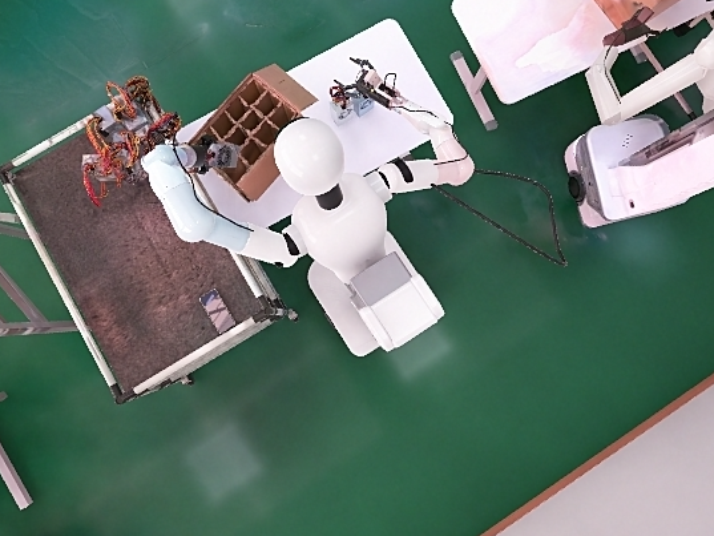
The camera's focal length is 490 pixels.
Work out how far the phone seen at (217,311) is from the camera's viewpoint. Report lengths in feet.
about 6.4 feet

What's nearer the camera in this picture, the grey power supply seen at (132,99) or pixel (476,240)?
the grey power supply seen at (132,99)

Quick check: how far is the grey power supply seen at (132,99) from pixel (476,240)? Report lengths in feet.
about 6.1 feet

Tell me if pixel (178,108) is nearer to the camera than 7 feet. Return a boolean.
false

Estimate the distance that separates pixel (395,412) and the phone seen at (217,311). Report lengths in feet.
about 4.0 feet

Give the depth of pixel (395,412) relative to the camera. Report lengths in feet.
about 8.8 feet

Estimate the distance between the camera and pixel (305,140). Report lengths in feet.
about 4.0 feet

What's the camera-distance offset of pixel (422,386) beyond pixel (228,109)? Report lengths in feet.
about 2.3 feet

